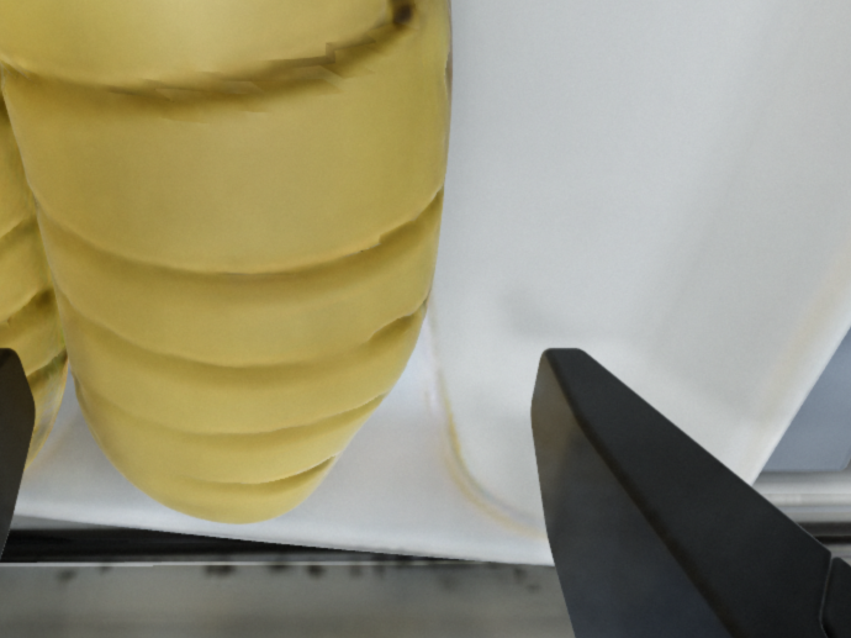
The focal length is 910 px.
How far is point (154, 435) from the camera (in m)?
0.121
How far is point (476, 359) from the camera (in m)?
0.157
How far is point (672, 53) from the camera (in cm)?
11.9
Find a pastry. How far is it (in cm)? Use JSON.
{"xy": [176, 77], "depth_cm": 8.5}
